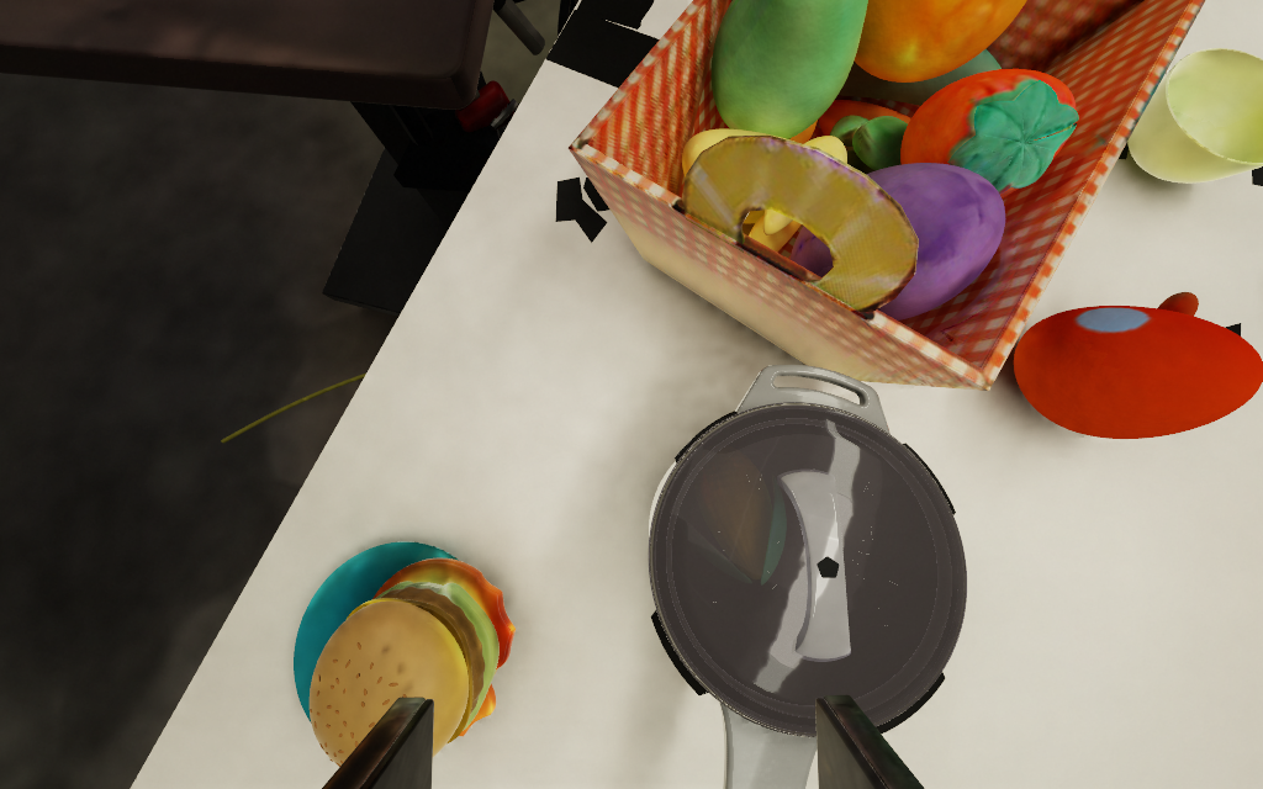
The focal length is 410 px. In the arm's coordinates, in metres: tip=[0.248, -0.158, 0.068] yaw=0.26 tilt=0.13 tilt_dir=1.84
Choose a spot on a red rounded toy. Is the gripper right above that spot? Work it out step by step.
Red rounded toy: pixel (1098, 365)
Where the gripper would land: (630, 567)
Error right in the image ≈ 0.218 m
Error up in the image ≈ 0.099 m
Image right, in the arm's axes = (cos(yaw), sin(yaw)) = (cos(0.26), sin(0.26)) = (0.966, 0.257)
Image up, in the arm's axes = (-sin(yaw), cos(yaw)) = (-0.257, 0.966)
Move = error right × image right + error up × image up = 0.218 × (0.966, 0.257) + 0.099 × (-0.257, 0.966) = (0.185, 0.152) m
Target = tip + move = (0.248, -0.158) + (0.185, 0.152) = (0.433, -0.006) m
Distance to move = √(0.185² + 0.152²) = 0.239 m
Lined up (within 0.02 m)? 0.239 ≥ 0.02, so no
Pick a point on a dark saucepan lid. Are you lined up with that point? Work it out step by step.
Dark saucepan lid: pixel (741, 531)
Where the gripper would land: (630, 567)
Error right in the image ≈ 0.038 m
Error up in the image ≈ 0.031 m
Image right, in the arm's axes = (cos(yaw), sin(yaw)) = (cos(0.26), sin(0.26)) = (0.966, 0.257)
Image up, in the arm's axes = (-sin(yaw), cos(yaw)) = (-0.257, 0.966)
Move = error right × image right + error up × image up = 0.038 × (0.966, 0.257) + 0.031 × (-0.257, 0.966) = (0.029, 0.040) m
Target = tip + move = (0.248, -0.158) + (0.029, 0.040) = (0.277, -0.118) m
Distance to move = √(0.029² + 0.040²) = 0.049 m
Lined up (within 0.02 m)? 0.049 ≥ 0.02, so no
